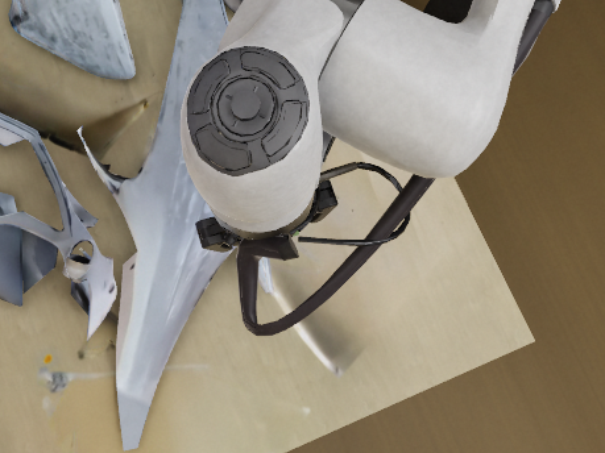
- the point at (136, 195) depth from viewpoint (centimetres): 72.9
- the point at (394, 223) depth from viewpoint (centimetres): 47.1
- the point at (432, 86) depth from viewpoint (centimetres): 35.7
- the point at (326, 127) depth from viewpoint (centimetres): 39.9
